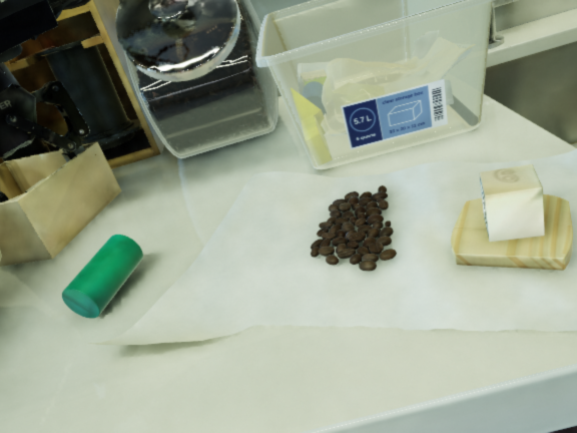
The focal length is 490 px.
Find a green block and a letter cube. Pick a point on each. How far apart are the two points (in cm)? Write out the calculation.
Green block: at (89, 294), depth ≈ 33.1 cm
Letter cube: at (514, 190), depth ≈ 26.2 cm
Offset across the image ≈ 26.4 cm
Depth offset = 33.1 - 26.2 = 6.9 cm
Straight-line distance = sqrt(offset across the image^2 + depth offset^2) = sqrt(26.4^2 + 6.9^2) = 27.3 cm
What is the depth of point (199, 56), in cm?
48.8
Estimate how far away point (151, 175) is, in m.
0.578
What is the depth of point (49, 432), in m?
0.261
